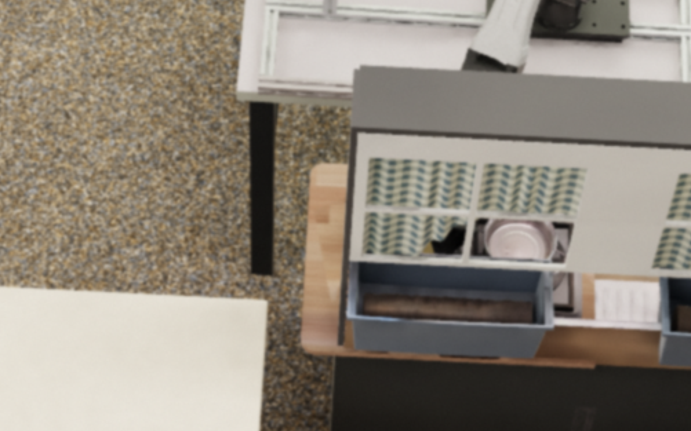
1. I need to know: is the spot at (542, 281) over 2.3 m from the camera? Return a boolean.
True
2. Not the pixel distance, the real one: how far is the spot at (151, 75) from the spot at (625, 368)?
1.16 m.
3. How far would I have to move to get from the spot at (39, 156) to the spot at (542, 281) in a straight line?
1.16 m.
4. What's the z-distance of the spot at (625, 368) from the camera?
3.00 m.
5. Would the spot at (39, 156) be farther from the viewpoint than the spot at (651, 285)? Return a boolean.
True
